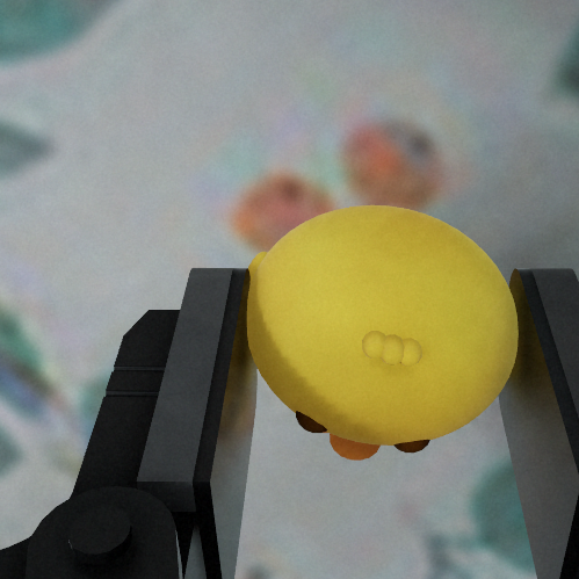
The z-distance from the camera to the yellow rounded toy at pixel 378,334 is 4 in.
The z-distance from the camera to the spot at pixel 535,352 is 4 in.
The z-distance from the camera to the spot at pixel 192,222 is 8 in.
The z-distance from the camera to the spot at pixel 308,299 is 4 in.
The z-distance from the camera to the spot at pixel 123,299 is 8 in.
